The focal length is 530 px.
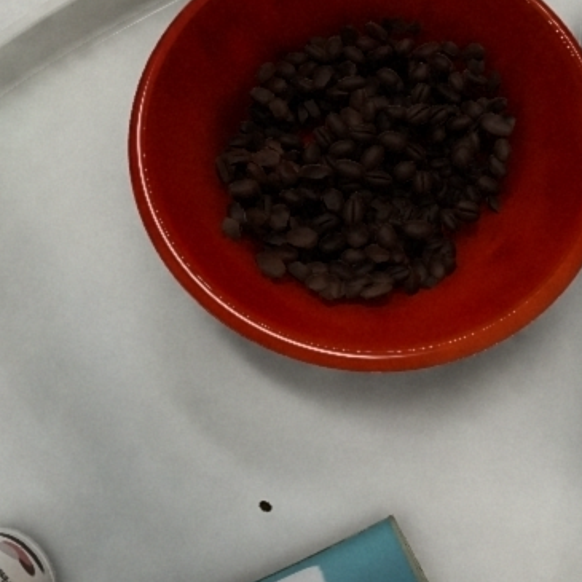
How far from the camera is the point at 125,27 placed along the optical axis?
235 mm

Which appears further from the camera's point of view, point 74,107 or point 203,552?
point 74,107

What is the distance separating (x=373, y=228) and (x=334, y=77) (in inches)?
2.58

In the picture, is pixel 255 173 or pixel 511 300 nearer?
pixel 511 300

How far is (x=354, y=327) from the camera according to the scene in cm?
17.0

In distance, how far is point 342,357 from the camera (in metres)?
0.150

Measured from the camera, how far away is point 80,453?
21.2cm

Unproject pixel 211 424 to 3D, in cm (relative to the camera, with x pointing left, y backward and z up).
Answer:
(3.3, -20.9, -5.4)

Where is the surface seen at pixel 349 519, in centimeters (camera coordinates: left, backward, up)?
(-2.2, -20.0, -9.2)

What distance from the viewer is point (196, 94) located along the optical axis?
0.187m

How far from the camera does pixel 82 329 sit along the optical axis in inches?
8.58

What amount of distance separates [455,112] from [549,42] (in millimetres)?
48

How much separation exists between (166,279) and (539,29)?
0.177m

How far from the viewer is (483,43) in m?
0.187

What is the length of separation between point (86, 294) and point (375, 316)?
0.125 meters

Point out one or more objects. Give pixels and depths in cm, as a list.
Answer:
- white small bottle (2,566): 17.9 cm

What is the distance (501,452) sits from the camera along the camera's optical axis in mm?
198

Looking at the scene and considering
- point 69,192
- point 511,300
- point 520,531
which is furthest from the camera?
point 69,192
